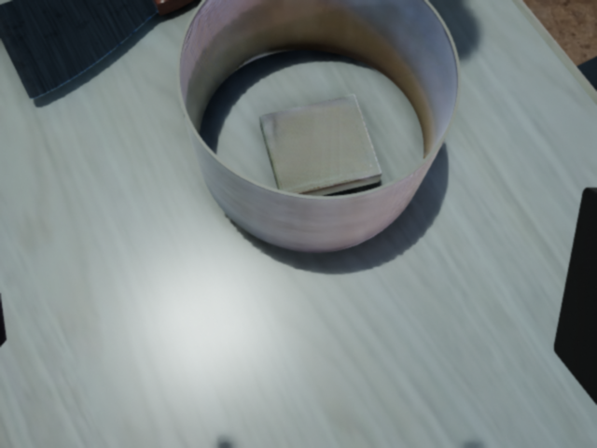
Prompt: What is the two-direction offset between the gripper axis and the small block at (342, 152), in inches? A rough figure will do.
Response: It's 1 inch to the right and 1 inch down in the gripper's frame.

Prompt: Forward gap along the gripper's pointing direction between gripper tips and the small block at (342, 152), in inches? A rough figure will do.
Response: 8 inches or so.

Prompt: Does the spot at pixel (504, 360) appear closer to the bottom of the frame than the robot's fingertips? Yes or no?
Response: Yes.

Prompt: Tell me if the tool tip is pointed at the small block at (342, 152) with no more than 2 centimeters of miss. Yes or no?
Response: no

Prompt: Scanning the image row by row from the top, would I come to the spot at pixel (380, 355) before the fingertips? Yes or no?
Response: No.

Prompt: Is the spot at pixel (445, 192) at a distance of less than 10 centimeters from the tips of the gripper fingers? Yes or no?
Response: no

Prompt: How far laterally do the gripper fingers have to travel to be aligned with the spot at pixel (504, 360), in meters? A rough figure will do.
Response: Best guess: 0.09 meters to the right.

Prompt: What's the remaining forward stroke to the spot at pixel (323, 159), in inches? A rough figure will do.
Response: Approx. 8 inches.

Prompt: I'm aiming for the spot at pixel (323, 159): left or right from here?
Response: Right, as far as I can tell.

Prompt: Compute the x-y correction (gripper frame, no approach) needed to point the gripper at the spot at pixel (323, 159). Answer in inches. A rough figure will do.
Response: The sideways and vertical offset from the gripper's axis to the spot at pixel (323, 159) is 1 inch to the right and 1 inch down.

